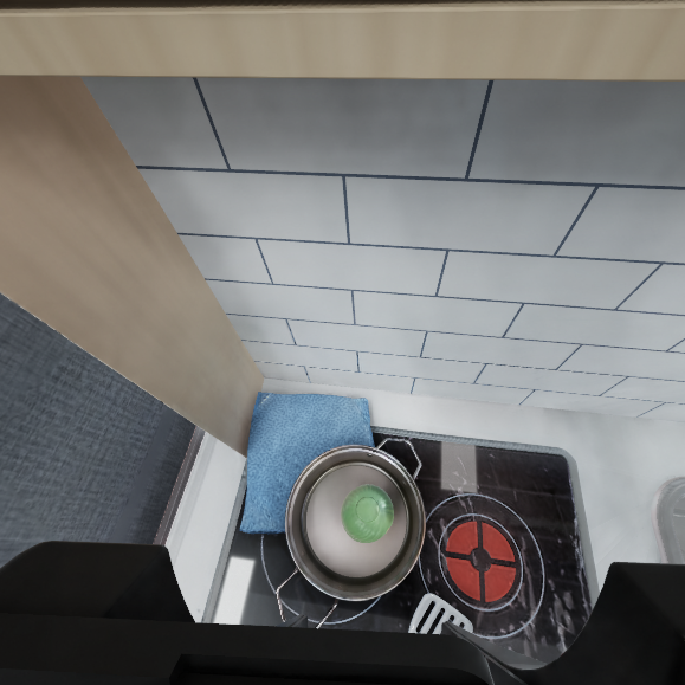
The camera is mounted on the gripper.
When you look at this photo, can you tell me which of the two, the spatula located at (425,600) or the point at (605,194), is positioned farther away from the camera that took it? The spatula located at (425,600)
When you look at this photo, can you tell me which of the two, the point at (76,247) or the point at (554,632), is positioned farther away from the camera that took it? The point at (554,632)
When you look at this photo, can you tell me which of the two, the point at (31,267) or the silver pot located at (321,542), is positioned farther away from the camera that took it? The silver pot located at (321,542)
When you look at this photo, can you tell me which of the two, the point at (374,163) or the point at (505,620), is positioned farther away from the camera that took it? The point at (505,620)
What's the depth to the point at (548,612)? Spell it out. Two hundred thirty-four millimetres
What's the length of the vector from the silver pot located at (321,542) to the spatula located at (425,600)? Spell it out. Eighty-two millimetres
